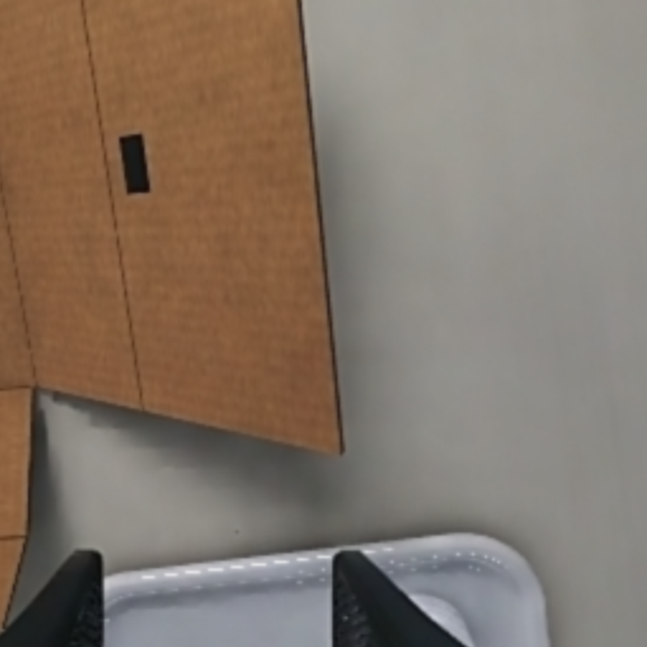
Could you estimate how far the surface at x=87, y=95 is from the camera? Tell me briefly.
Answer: 15.5 centimeters.
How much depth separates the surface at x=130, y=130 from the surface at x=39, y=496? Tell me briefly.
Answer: Estimated 7.9 centimeters.
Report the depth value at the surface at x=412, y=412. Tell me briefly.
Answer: 24.5 centimeters from the camera.
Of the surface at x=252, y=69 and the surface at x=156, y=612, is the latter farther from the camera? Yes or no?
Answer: Yes
